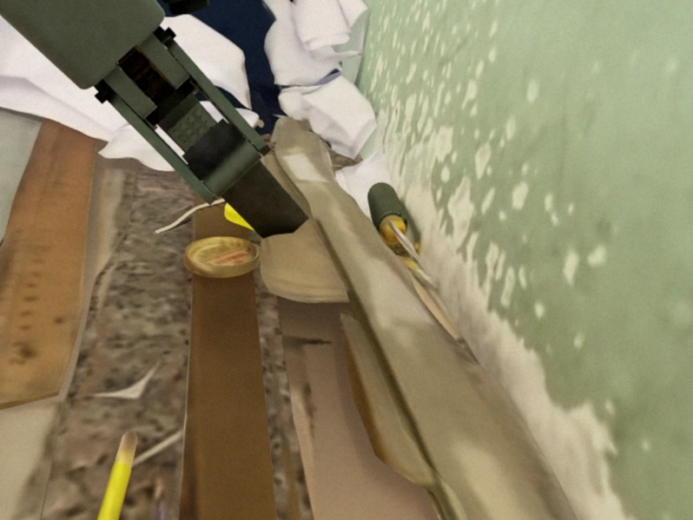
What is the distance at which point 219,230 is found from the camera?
32.9 cm

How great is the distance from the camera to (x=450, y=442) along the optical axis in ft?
0.64

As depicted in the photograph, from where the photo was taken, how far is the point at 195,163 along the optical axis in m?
0.24

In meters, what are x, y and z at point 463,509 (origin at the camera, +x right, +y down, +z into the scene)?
(0.035, 0.075, 0.178)

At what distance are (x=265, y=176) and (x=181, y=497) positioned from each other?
0.14 meters

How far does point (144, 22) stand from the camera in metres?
0.20

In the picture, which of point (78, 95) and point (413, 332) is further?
point (78, 95)

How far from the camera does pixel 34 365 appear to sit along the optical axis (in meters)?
0.21

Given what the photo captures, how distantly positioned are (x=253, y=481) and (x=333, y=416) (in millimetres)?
45

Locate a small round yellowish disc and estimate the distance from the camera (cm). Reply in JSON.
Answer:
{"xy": [198, 260], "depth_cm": 28.8}

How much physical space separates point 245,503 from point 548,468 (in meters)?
0.10

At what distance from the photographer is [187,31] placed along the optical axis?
0.45 m

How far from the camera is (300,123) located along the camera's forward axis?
0.47m

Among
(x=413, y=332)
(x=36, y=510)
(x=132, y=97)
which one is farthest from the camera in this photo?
(x=413, y=332)

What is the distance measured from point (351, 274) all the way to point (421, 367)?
2.26 inches

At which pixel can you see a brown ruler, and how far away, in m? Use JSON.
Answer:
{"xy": [229, 511], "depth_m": 0.173}

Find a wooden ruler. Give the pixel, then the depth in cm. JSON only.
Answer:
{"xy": [36, 344], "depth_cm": 22.2}

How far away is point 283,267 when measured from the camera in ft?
0.87

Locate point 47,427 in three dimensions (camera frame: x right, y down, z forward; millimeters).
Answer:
(-98, 55, 192)

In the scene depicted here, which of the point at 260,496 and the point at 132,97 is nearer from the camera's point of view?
the point at 260,496
